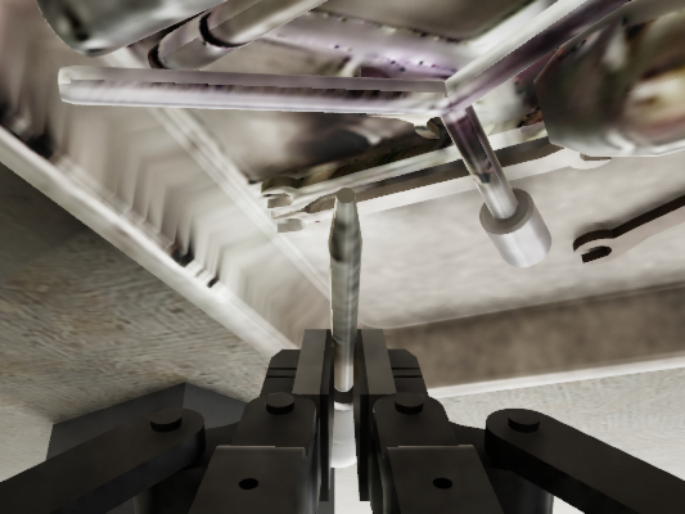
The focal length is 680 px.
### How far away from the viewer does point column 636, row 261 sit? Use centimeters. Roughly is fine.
28

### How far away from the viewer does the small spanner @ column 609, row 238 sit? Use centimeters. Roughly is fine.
25

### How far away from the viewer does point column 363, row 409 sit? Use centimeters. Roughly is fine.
12

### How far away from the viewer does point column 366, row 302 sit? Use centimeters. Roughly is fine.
31

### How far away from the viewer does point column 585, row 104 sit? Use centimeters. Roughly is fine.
15

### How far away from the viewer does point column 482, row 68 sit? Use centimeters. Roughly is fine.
17

